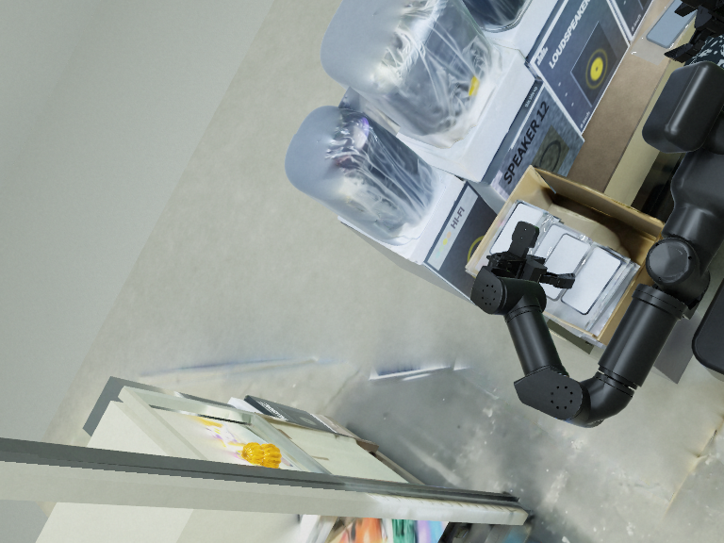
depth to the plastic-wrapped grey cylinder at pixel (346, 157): 1.60 m.
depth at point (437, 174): 1.87 m.
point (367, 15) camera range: 1.63 m.
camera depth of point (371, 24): 1.62 m.
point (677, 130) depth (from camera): 1.26 m.
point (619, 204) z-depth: 1.79 m.
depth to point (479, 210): 2.01 m.
